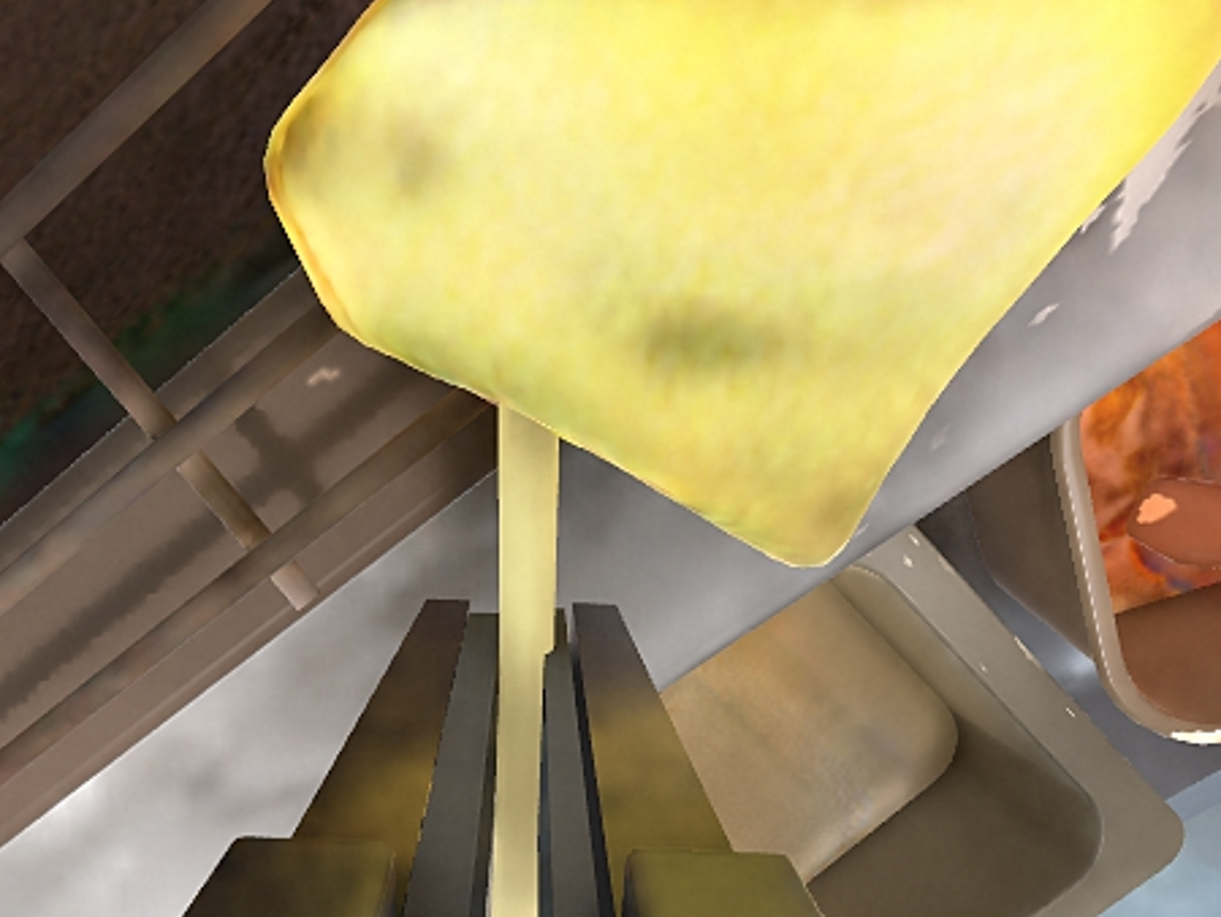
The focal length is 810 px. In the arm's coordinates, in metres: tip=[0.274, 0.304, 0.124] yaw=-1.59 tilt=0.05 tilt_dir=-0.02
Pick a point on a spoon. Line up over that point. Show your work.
Spoon: at (1195, 527)
Spot straight below the gripper: (522, 581)
Gap right in the picture ≈ 0.217 m
Gap up in the picture ≈ -0.018 m (measured in the arm's xy plane; from this camera angle, the point appears above the landing spot)
Picture right, in the arm's axes = (cos(yaw), sin(yaw)) = (cos(-1.59), sin(-1.59)) = (-0.019, -1.000)
Picture up, in the arm's axes = (-sin(yaw), cos(yaw)) = (1.000, -0.019)
Move = gap right * picture right + gap up * picture up = 0.217 * (-0.019, -1.000) + (-0.018) * (1.000, -0.019) = (-0.022, -0.217) m
Target = tip + move = (0.274, 0.304) + (-0.022, -0.217) = (0.252, 0.087) m
Distance to move = sqrt((-0.022)^2 + (-0.217)^2) = 0.218 m
Lined up to begin with (within 0.02 m)? 0.218 >= 0.02, so no
